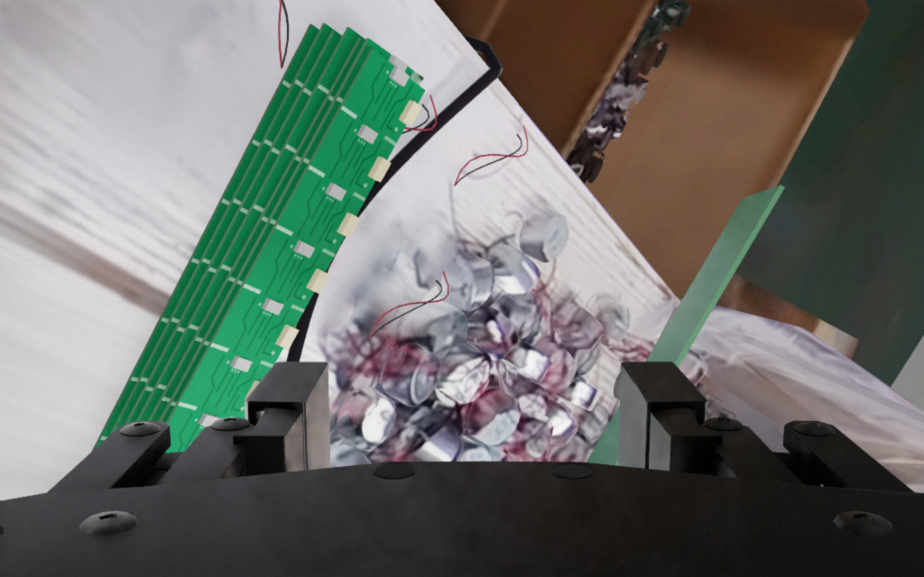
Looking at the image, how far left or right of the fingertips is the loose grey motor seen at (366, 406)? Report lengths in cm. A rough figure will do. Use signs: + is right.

-4

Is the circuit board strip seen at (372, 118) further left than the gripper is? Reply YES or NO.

YES

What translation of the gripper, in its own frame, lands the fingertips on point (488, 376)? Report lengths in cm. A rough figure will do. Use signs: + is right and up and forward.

1, -8, 32

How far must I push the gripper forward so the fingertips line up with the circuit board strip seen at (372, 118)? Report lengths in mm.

226

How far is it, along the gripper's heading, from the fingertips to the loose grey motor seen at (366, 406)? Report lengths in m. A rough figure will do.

0.29

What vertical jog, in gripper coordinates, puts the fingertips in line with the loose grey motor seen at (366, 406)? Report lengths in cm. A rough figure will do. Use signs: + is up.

-8

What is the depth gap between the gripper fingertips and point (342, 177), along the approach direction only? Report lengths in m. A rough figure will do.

0.22

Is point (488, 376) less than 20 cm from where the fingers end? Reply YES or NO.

NO

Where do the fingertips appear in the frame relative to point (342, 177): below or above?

below

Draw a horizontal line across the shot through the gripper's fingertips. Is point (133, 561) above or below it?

below

